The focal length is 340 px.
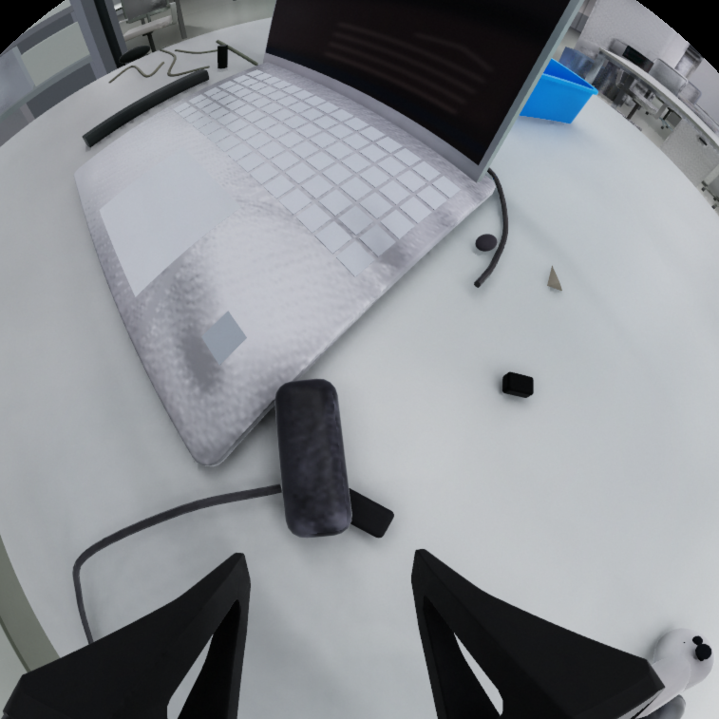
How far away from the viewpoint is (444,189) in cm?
24.6

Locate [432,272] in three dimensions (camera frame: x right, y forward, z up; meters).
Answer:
(0.050, 0.229, 0.061)

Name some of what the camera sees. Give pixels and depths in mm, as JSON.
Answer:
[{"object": "silver laptop", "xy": [327, 122], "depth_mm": 275}, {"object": "black power adapter", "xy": [314, 498], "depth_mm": 131}, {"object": "black bar", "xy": [170, 87], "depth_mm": 313}]

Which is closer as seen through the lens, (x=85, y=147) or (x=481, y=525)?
(x=481, y=525)

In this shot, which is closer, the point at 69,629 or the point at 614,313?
the point at 69,629

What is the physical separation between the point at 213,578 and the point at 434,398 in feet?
0.506

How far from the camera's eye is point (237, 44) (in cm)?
42.7

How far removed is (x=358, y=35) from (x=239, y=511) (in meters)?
0.431

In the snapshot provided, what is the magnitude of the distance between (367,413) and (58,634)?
26.7 centimetres

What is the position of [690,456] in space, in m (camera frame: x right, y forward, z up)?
(0.301, 0.197, -0.072)

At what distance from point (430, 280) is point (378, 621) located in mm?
212

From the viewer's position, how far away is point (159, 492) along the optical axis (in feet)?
0.523

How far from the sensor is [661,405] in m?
0.212

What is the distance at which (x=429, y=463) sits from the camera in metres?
0.180

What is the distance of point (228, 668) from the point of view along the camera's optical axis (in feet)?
0.188

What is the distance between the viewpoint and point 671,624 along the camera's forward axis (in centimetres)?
13.9

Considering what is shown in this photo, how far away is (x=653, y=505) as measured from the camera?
0.179 m

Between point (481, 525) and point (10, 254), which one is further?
point (10, 254)
